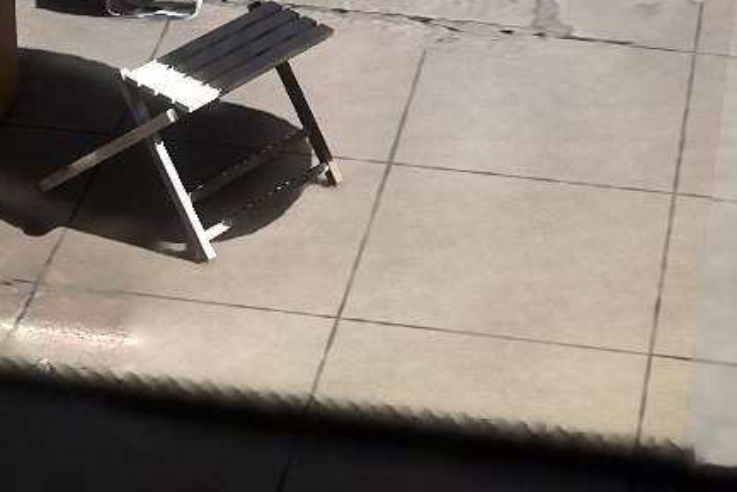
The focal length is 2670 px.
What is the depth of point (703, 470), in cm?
394.3
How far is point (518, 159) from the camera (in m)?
4.72
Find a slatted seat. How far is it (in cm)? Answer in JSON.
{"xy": [234, 62], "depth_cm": 441.4}
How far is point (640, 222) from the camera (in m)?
4.55
